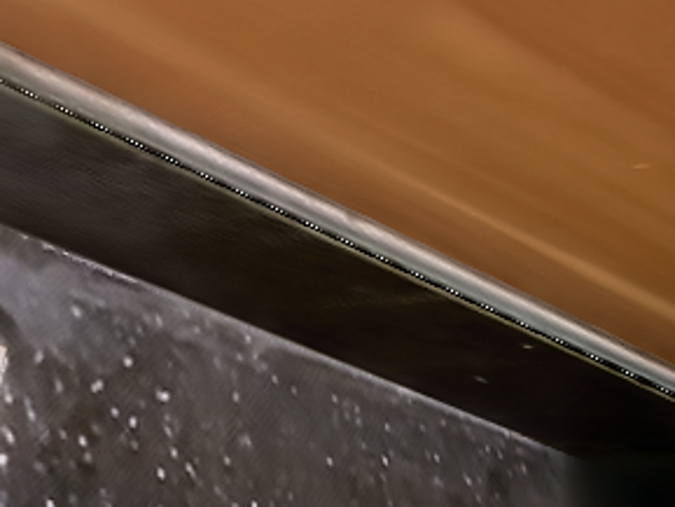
If you stretched a string from the spot at <629, 141> straight to the spot at <328, 412>, how long would it be? A rough figure will do. Don't use digits.
Answer:
eight inches
Pick the farther one: the spot at <47, 267> or the spot at <328, 412>.
Answer:
the spot at <328, 412>
What is the distance between the camera and the spot at <246, 15>? A rough figure will do. Don't use digits.
Answer:
thirteen inches
